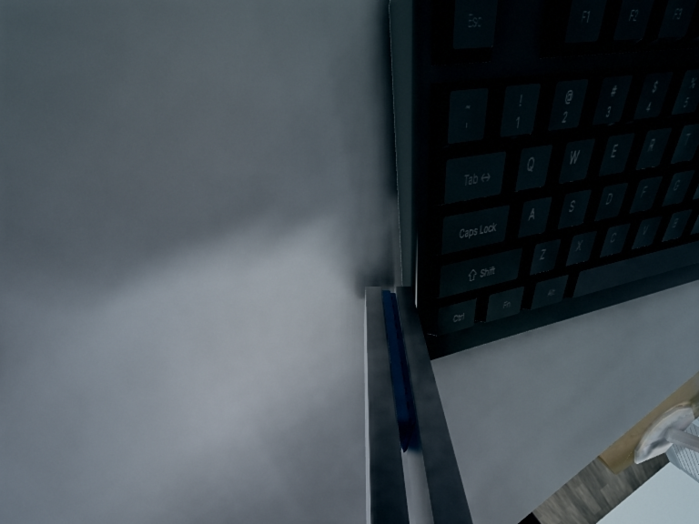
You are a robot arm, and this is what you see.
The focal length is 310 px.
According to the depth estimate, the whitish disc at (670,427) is 108 cm from the camera.
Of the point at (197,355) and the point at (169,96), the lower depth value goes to the point at (169,96).
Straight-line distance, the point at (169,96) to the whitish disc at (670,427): 167 cm.
